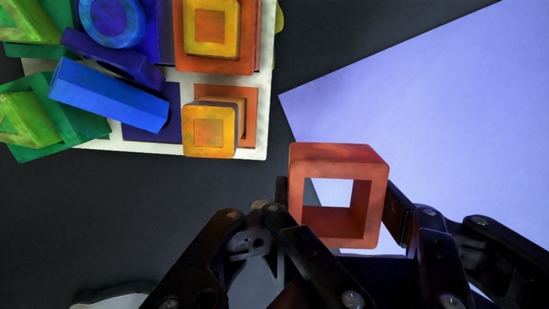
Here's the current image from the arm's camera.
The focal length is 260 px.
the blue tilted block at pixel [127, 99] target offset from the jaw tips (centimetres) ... 15 left, 5 up and 4 forward
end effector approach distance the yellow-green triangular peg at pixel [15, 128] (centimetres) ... 1
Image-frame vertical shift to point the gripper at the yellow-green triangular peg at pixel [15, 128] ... up
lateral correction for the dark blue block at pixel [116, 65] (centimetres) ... 15 left
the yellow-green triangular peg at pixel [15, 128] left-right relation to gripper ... left
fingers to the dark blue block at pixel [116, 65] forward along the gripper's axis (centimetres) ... 3
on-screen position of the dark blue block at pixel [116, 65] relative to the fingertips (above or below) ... above
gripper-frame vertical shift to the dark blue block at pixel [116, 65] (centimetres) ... 8 up
